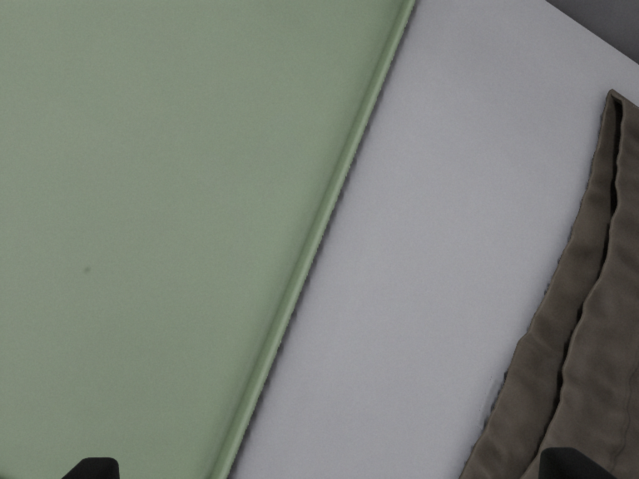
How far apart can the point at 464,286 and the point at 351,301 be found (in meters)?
0.067

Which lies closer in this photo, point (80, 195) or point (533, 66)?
point (80, 195)

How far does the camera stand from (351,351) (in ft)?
1.038

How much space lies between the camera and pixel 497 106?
1.316 feet

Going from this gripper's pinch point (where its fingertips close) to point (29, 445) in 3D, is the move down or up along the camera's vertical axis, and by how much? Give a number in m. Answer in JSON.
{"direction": "down", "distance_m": 0.034}

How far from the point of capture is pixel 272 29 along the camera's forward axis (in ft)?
1.148

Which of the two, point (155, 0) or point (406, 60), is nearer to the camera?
point (155, 0)

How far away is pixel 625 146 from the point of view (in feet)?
1.362

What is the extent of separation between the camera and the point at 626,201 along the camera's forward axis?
0.399 metres

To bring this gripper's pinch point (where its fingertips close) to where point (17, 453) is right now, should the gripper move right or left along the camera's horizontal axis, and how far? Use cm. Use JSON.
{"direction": "left", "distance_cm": 11.3}

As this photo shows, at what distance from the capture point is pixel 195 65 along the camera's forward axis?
1.069ft

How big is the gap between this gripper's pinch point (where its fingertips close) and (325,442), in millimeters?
192

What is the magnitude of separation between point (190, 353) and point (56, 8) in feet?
0.554

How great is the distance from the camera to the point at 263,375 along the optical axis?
278 mm

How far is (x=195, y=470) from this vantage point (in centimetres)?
27.0

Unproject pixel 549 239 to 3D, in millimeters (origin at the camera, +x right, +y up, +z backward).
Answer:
(132, 0, -386)

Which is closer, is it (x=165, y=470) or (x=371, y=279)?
(x=165, y=470)

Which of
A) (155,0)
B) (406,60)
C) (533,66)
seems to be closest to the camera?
(155,0)

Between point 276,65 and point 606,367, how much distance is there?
0.771ft

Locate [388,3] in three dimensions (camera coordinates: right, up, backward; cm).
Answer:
(4.0, 13.6, -38.7)

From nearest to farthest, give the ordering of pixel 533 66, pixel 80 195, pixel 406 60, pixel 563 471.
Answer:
pixel 563 471, pixel 80 195, pixel 406 60, pixel 533 66

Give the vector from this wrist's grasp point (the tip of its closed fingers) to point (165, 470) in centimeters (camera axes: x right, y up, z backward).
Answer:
(-6.2, -4.9, -15.4)

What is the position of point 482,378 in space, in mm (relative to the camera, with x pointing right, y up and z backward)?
(83, -71, -340)

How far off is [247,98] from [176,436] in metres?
0.163

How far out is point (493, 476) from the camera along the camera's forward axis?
1.033 ft

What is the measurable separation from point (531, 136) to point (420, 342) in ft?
0.509

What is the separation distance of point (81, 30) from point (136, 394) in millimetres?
167
